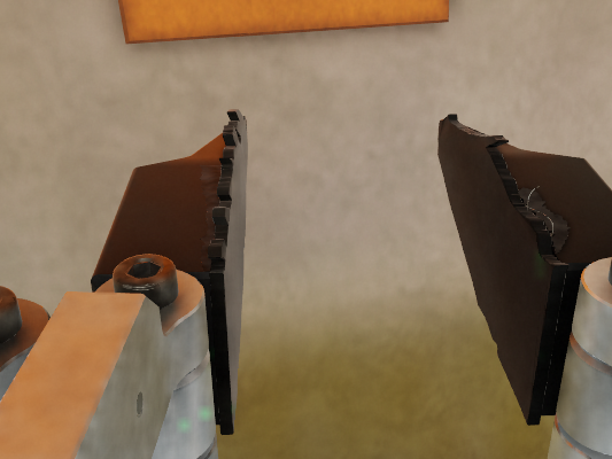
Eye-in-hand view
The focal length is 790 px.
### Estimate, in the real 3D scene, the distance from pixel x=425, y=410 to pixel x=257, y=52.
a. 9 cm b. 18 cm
b

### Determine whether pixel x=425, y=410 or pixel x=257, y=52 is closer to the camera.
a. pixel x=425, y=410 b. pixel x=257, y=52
b

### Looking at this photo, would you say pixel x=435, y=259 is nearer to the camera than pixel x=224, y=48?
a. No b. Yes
a

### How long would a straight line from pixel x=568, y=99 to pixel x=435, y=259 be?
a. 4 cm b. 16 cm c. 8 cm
c

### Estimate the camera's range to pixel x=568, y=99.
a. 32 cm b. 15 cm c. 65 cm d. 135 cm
a

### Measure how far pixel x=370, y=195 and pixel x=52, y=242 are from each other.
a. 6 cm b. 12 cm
b

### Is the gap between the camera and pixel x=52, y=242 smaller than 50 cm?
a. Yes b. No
a

